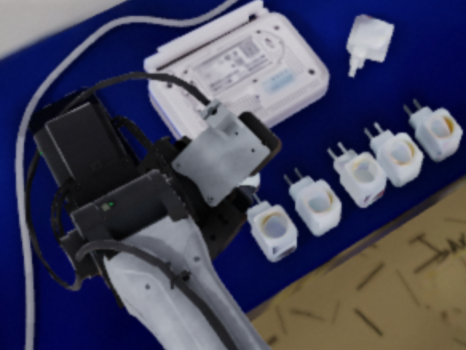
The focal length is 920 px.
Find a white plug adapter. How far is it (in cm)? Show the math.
Position in the image: (434, 136)
Opposite edges: (413, 99), (453, 153)
Size in the image = √((453 − 413)² + (153 − 99)²) = 67 px
Physical size ≈ 7.7 cm
Distance = focal length × physical size / size in the image = 920 × 7.7 / 67 = 105.7 cm
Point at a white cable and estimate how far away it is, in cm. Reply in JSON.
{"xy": [19, 136], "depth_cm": 99.0}
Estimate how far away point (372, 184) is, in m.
0.962
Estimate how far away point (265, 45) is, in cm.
104.7
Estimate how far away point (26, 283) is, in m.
0.920
